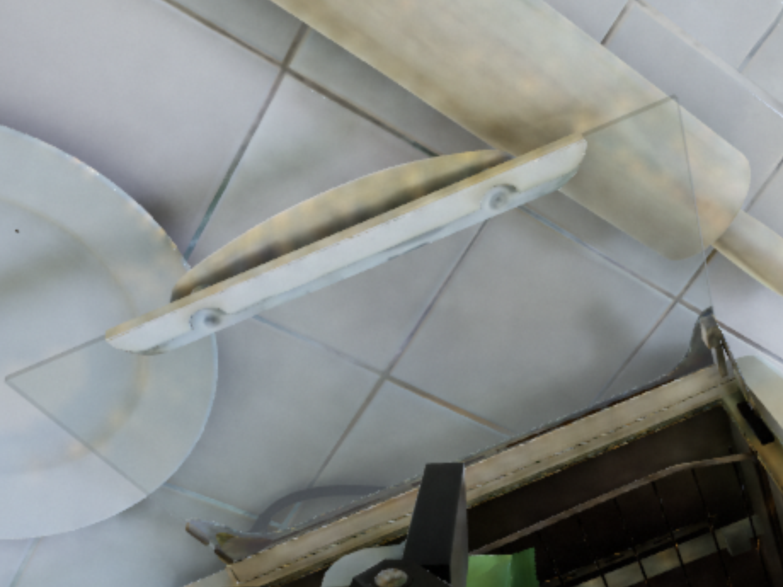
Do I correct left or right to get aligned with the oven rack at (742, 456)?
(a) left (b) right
(b) right
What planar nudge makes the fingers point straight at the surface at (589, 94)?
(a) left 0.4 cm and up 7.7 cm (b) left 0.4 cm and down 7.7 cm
(a) left 0.4 cm and up 7.7 cm
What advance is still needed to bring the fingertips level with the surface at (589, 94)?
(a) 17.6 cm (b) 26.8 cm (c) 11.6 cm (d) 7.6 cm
(a) 17.6 cm
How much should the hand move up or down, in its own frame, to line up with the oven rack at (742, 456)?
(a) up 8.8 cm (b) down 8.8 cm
(b) down 8.8 cm
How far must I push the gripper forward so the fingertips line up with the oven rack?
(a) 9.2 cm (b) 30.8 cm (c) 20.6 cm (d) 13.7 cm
(c) 20.6 cm
